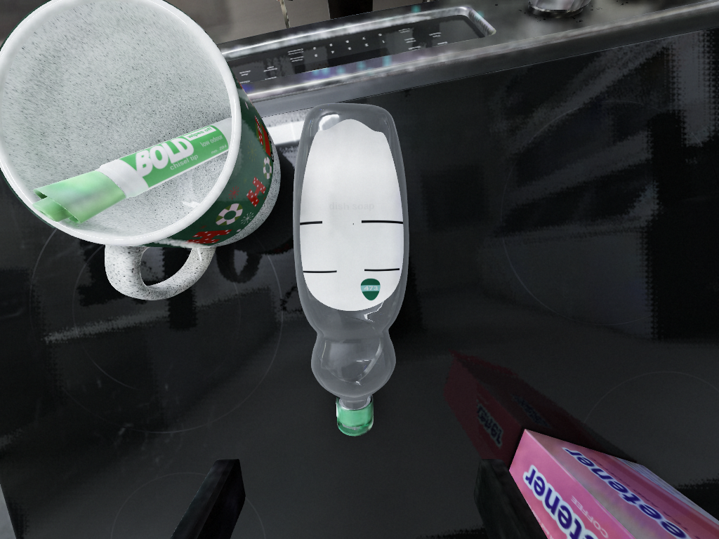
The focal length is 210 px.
Is it the clear plastic bottle at pixel (332, 220) or the green marker at pixel (185, 147) that's closer to the gripper fingers? Answer: the clear plastic bottle
Right or left: which way to slide the gripper toward the point at (161, 475)? Answer: left
Next target the point at (152, 35): what gripper-frame move gets the fingertips there in mm? Answer: left: 113 mm; up: 188 mm; forward: 76 mm
Along the gripper's pointing direction, how far is the fingertip plane from the point at (161, 475) in mm? Answer: approx. 76 mm
